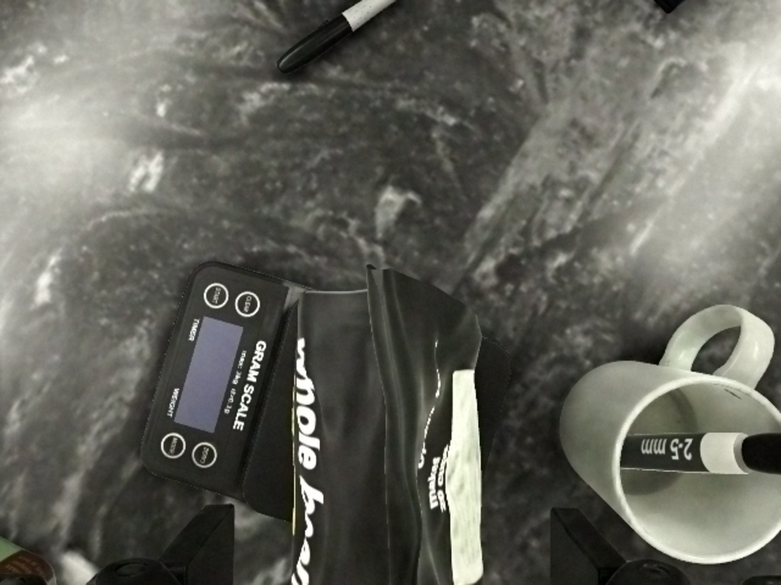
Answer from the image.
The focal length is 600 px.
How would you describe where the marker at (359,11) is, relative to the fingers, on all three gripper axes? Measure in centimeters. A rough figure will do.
2 cm to the left, 23 cm up and 19 cm forward, gripper frame.
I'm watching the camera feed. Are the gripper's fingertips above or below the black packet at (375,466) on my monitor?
In the picture, the gripper's fingertips are below the black packet at (375,466).
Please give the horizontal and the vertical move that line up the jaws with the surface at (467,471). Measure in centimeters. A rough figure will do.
Correction is 3 cm to the right and 0 cm up.
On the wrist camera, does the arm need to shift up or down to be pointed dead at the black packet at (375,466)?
Nudge it up.
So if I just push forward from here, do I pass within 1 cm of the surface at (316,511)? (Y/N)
N.
